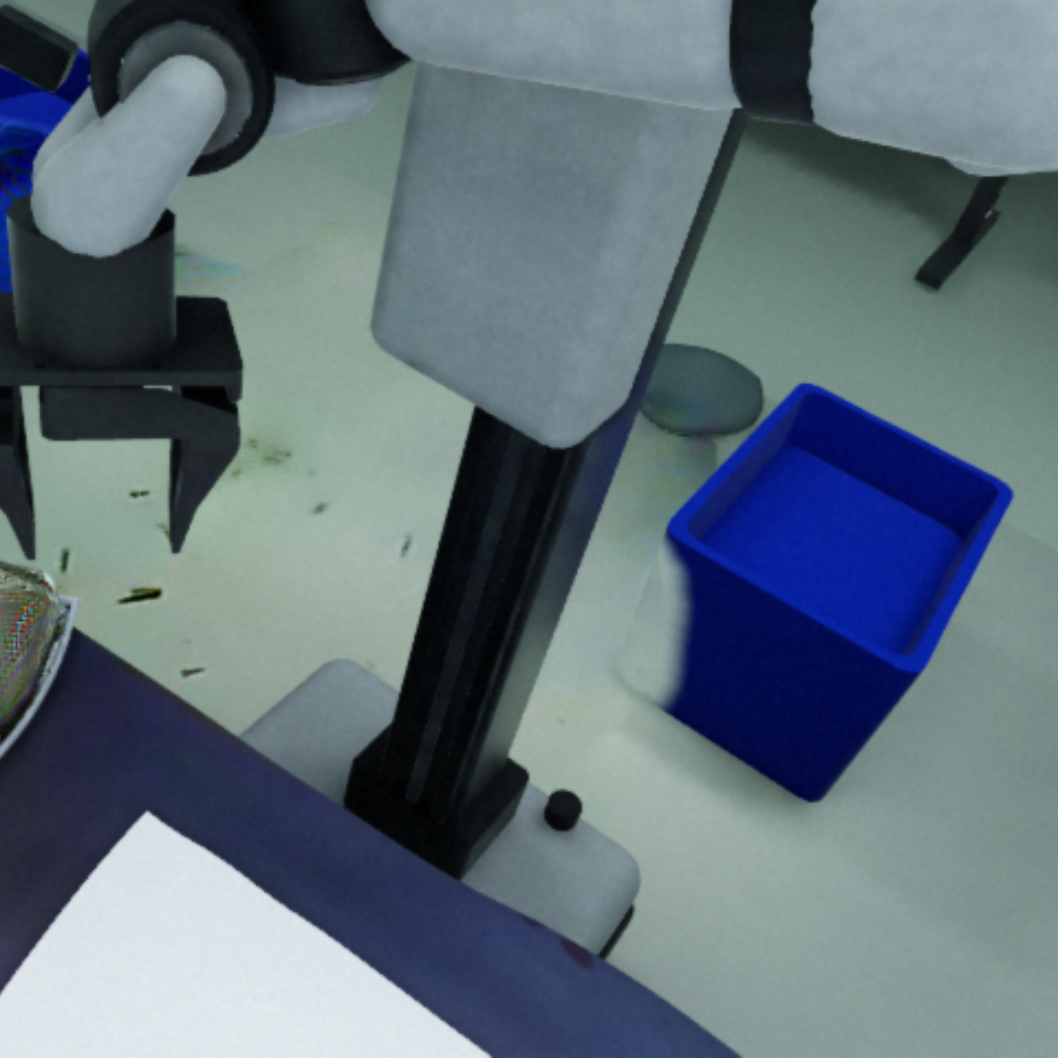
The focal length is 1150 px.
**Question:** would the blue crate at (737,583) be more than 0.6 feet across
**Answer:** yes

